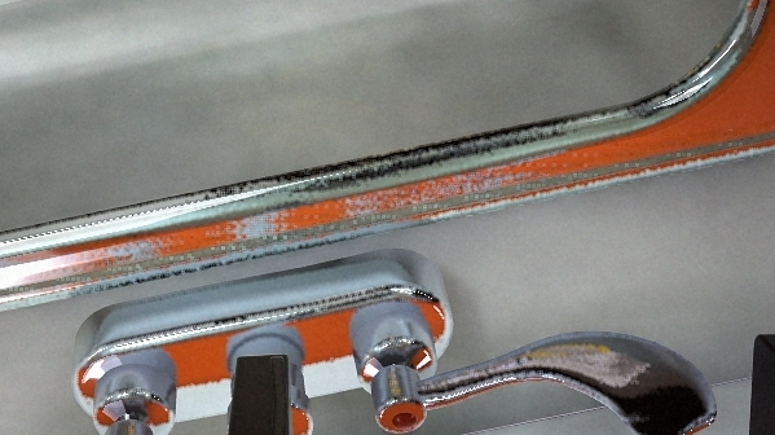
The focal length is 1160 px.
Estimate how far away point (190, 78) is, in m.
0.50
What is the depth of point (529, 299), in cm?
48.1
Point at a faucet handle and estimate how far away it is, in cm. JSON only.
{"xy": [648, 399], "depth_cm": 38.0}
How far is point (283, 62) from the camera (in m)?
0.50
